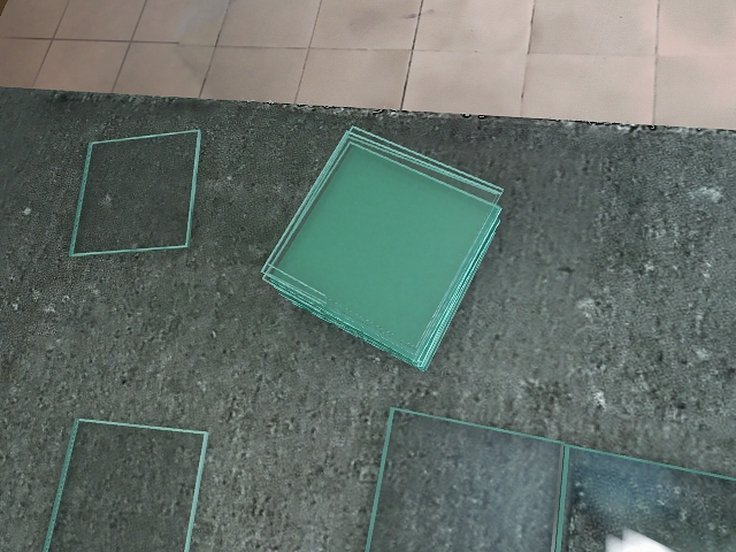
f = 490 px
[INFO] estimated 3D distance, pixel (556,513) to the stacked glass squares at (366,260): 17.4 cm
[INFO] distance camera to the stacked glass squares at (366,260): 26.9 cm
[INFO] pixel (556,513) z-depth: 26.8 cm
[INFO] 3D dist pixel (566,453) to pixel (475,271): 11.8 cm
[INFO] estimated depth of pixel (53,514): 32.0 cm
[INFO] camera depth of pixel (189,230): 36.4 cm
